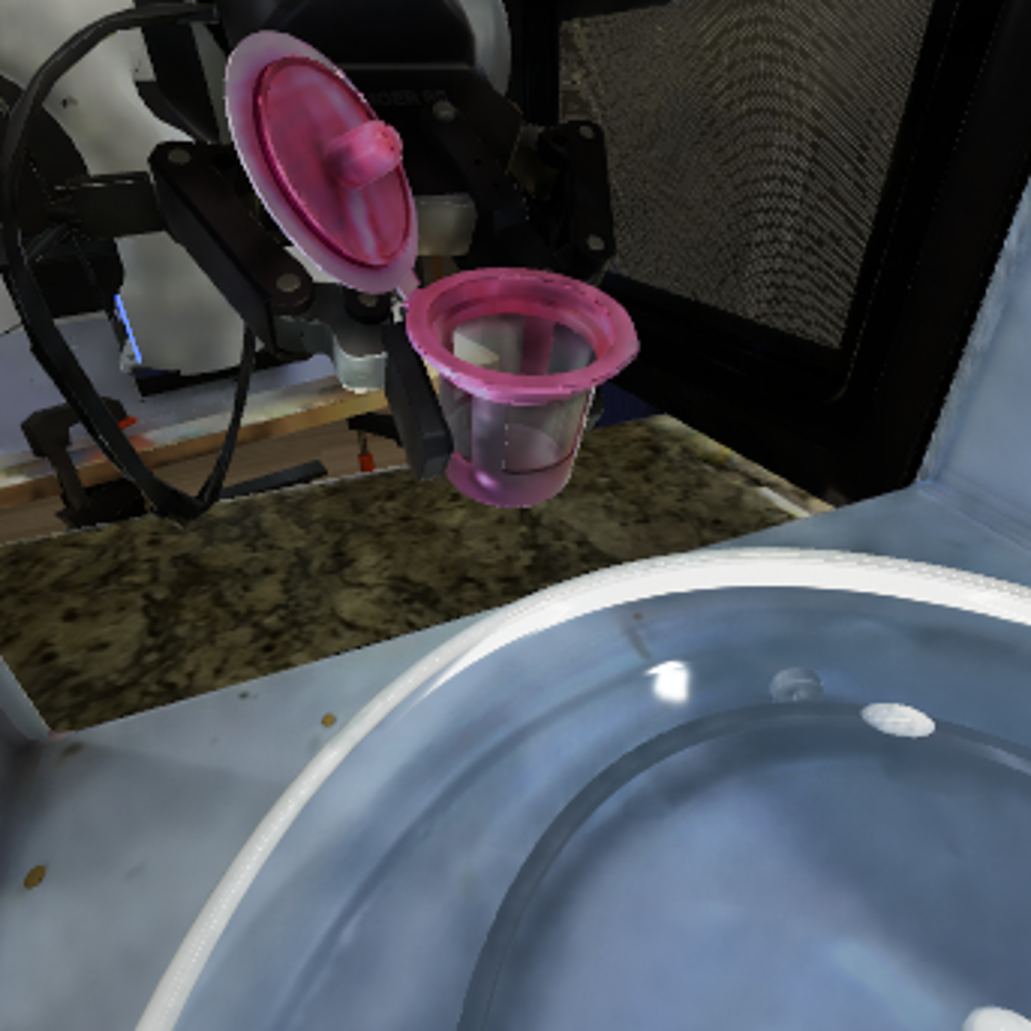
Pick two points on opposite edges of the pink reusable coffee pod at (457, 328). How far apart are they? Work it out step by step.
Actual span ≈ 9.0 cm
Endpoints: (231, 138), (582, 433)
Apparent span = √((582 - 231)² + (433 - 138)²) = 459 px
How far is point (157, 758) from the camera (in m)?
0.160
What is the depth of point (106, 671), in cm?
26.0
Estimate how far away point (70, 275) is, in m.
1.006
